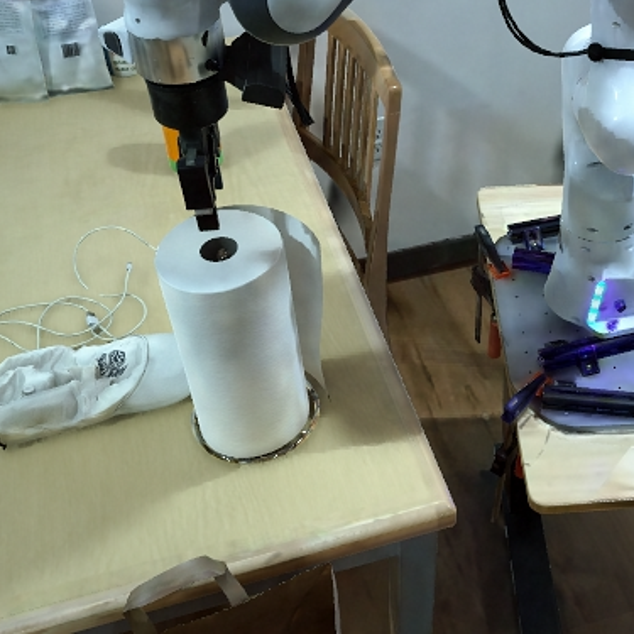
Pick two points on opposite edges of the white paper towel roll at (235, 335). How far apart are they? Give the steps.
Actual size: about 17.2 cm
Endpoints: (179, 348), (322, 316)
Apparent size = sqrt((322 - 179)^2 + (348 - 316)^2) = 147 px
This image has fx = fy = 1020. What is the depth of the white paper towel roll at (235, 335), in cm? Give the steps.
Distance from the camera = focal length * actual size / apparent size = 1020 * 17.2 / 147 = 119.3 cm
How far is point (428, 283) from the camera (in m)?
2.717
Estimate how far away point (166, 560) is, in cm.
116.2
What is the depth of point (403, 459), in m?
1.275
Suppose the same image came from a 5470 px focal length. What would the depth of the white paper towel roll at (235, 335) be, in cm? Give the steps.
Distance from the camera = focal length * actual size / apparent size = 5470 * 17.2 / 147 = 640.0 cm
